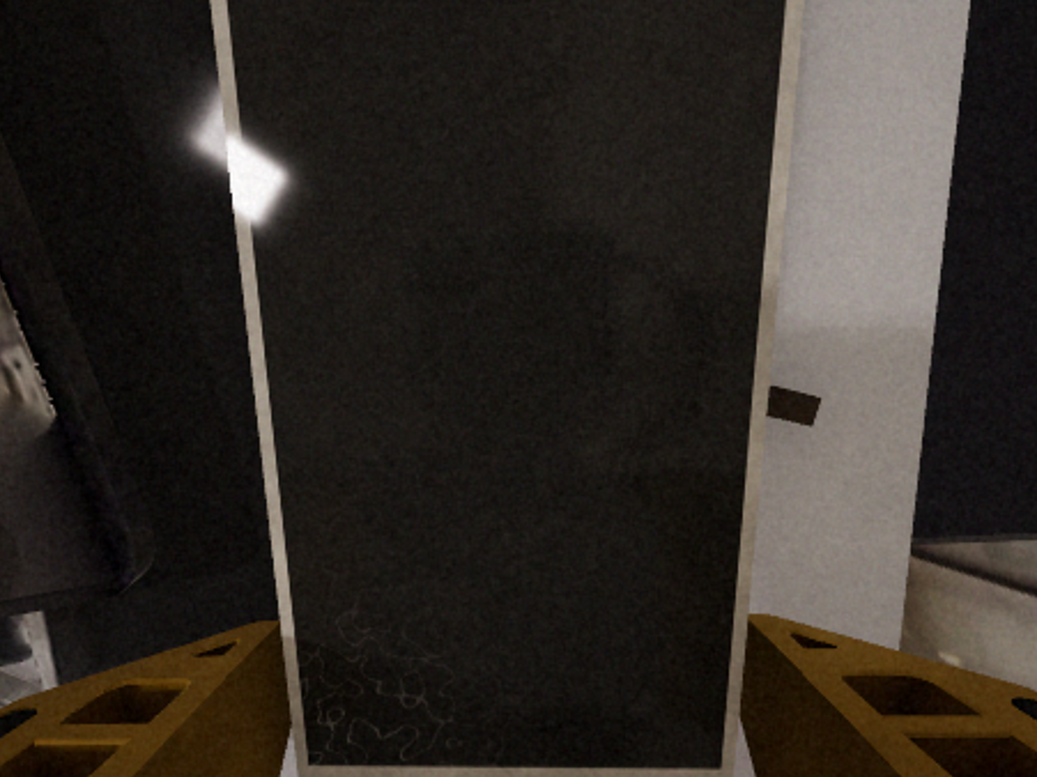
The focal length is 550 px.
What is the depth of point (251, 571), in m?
0.105
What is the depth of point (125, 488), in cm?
8.2
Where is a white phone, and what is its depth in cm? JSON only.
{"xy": [465, 311], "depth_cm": 7.6}
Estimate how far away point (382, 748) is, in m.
0.091
